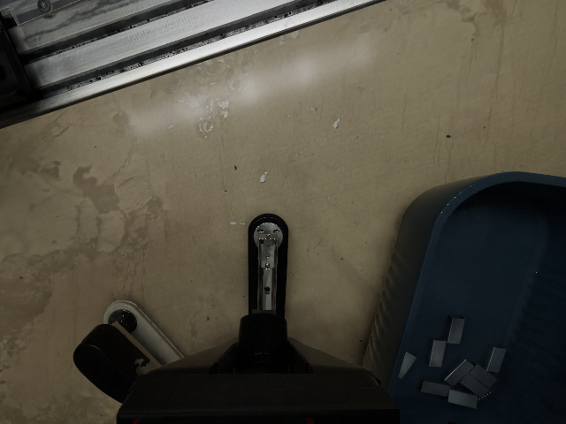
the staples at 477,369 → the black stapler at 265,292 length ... 23.1 cm
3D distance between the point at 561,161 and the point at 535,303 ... 13.4 cm
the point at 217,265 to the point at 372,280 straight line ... 15.2 cm
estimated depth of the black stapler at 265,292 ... 21.0 cm
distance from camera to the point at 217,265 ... 23.2 cm
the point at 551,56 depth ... 22.4 cm
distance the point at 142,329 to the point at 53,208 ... 14.3 cm
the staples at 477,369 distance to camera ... 25.8 cm
